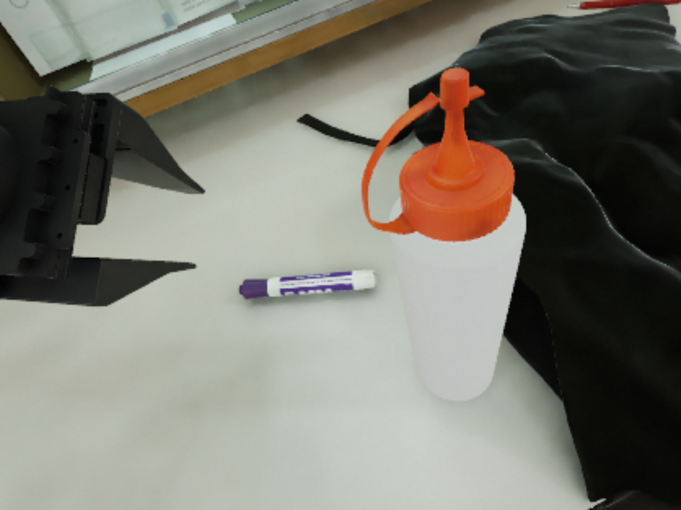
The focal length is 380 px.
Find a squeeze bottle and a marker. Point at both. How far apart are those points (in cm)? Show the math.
Squeeze bottle: pixel (473, 298), depth ≈ 15.5 cm
Marker: pixel (328, 281), depth ≈ 32.1 cm
Gap in the image plane ≈ 6.2 cm
Depth gap = 32.1 − 15.5 = 16.6 cm
Distance = √(gap in the image plane² + depth gap²) = √(6.2² + 16.6²) = 17.7 cm
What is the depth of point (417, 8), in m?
0.70
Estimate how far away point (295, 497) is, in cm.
23.7
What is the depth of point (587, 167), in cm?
30.3
